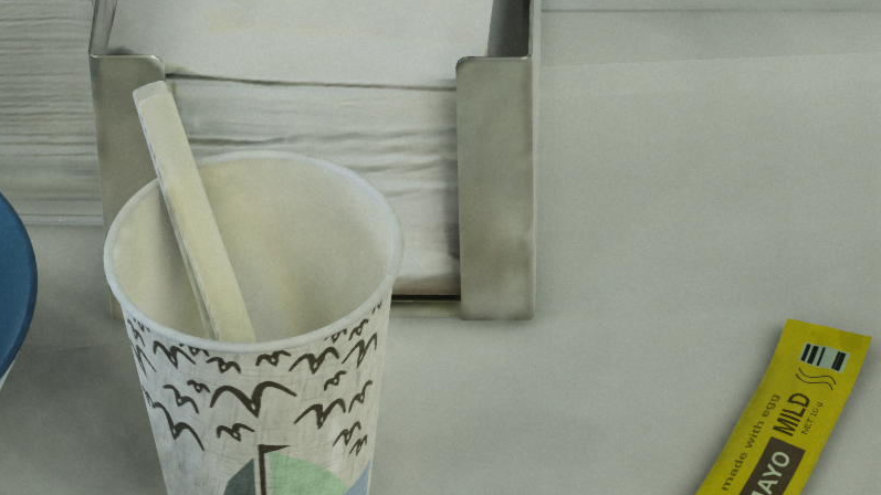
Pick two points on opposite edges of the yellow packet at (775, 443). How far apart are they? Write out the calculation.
True span ≈ 2.8 cm
Edges: (737, 423), (814, 465)
Span in the image = √((814 - 737)² + (465 - 423)²) = 88 px
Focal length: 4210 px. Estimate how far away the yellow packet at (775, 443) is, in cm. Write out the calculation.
Depth = focal length × true span / span in the image = 4210 × 2.8 / 88 = 134.0 cm
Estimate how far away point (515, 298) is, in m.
1.37
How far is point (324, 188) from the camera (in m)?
1.27
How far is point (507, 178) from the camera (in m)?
1.34
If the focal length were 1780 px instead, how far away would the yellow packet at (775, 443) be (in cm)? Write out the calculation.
Depth = focal length × true span / span in the image = 1780 × 2.8 / 88 = 56.6 cm
